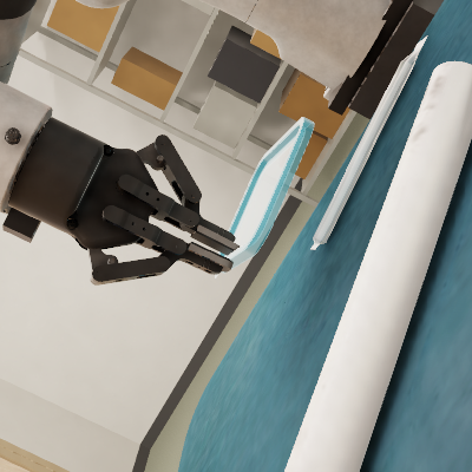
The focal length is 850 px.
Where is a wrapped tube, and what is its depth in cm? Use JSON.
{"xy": [346, 183], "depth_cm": 77.8}
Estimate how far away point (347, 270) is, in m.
0.68
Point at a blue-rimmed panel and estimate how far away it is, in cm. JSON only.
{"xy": [262, 218], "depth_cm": 59.9}
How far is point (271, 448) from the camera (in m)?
0.64
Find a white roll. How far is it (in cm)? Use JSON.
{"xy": [388, 281], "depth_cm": 48.5}
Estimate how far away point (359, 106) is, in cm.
101.1
